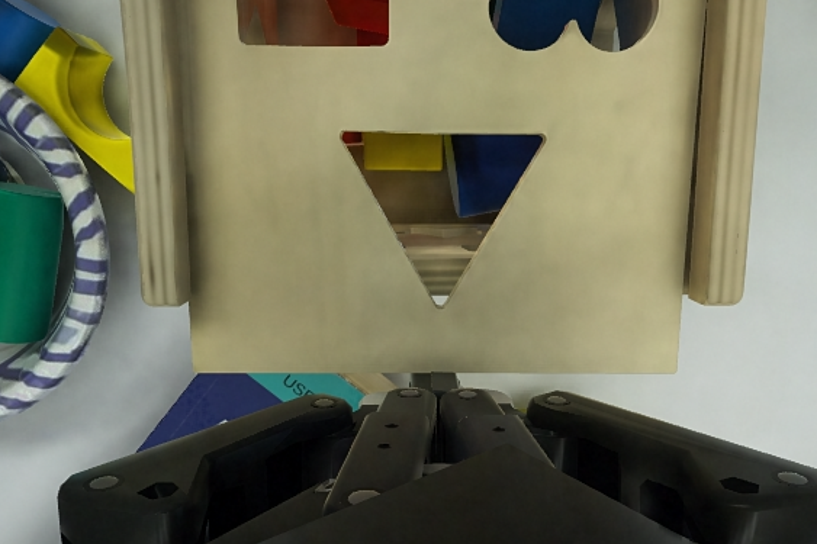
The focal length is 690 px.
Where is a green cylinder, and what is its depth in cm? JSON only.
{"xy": [19, 289], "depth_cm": 26.9}
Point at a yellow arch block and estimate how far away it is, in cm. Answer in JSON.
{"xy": [81, 74], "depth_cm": 26.7}
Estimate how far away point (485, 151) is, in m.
0.250
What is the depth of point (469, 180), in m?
0.252
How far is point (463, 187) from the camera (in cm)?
25.3
